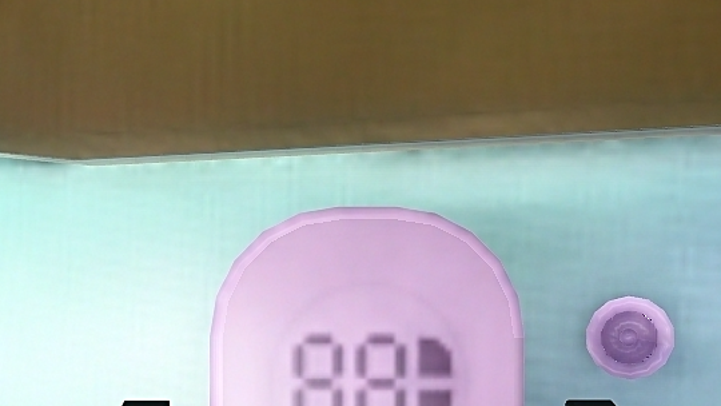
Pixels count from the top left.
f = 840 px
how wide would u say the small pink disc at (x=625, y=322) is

Roughly 1.1 centimetres.

